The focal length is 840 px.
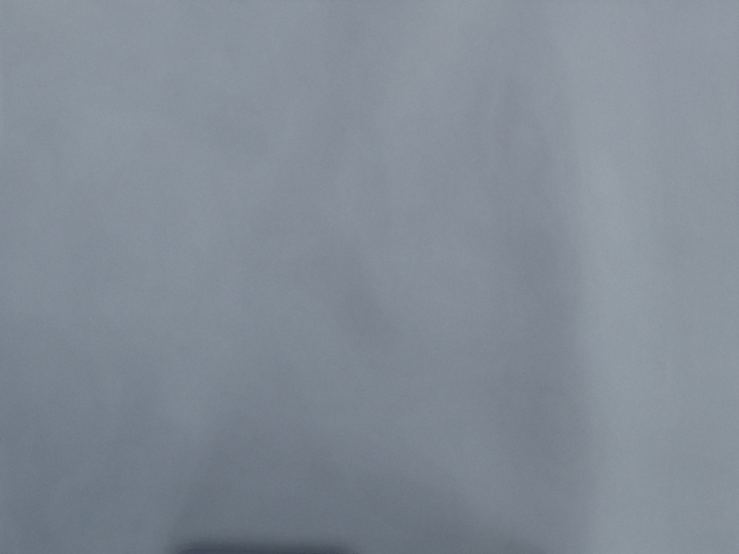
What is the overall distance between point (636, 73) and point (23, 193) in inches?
5.10

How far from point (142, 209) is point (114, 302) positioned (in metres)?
0.020

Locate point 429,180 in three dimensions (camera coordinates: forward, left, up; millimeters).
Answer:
(173, -12, 20)

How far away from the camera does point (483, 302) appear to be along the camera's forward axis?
0.552 feet

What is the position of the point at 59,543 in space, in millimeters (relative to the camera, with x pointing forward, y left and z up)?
(160, 59, -51)

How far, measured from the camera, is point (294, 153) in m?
0.174

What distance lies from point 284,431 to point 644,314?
7.5 cm

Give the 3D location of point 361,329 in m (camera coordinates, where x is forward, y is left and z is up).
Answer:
(0.167, 0.002, -0.010)

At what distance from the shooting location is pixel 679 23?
179 millimetres

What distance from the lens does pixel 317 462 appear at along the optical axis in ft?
0.534

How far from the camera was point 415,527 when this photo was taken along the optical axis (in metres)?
0.160

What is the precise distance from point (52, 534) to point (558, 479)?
0.319 feet

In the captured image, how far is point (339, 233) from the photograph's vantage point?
0.171 metres

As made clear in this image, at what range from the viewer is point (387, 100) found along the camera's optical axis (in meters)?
0.176

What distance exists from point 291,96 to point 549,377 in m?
0.078

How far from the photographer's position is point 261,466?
16.3 centimetres

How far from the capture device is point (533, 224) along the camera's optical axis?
171 millimetres

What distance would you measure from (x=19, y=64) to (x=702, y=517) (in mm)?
166
